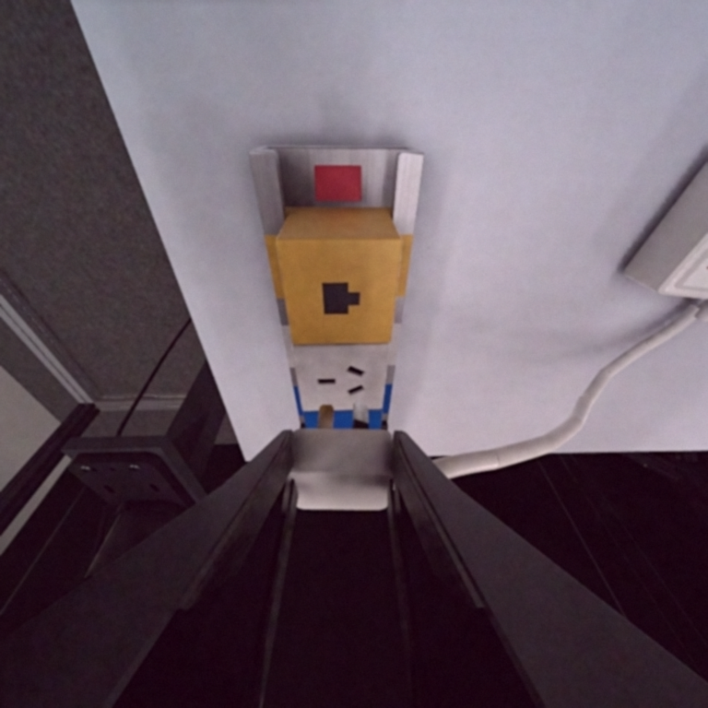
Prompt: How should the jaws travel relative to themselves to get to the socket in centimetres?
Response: It needs 1 cm to the left, 1 cm up and 5 cm forward.

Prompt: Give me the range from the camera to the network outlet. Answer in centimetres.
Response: It's about 10 cm away.

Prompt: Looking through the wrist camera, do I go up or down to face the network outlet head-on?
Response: Up, toward the network outlet.

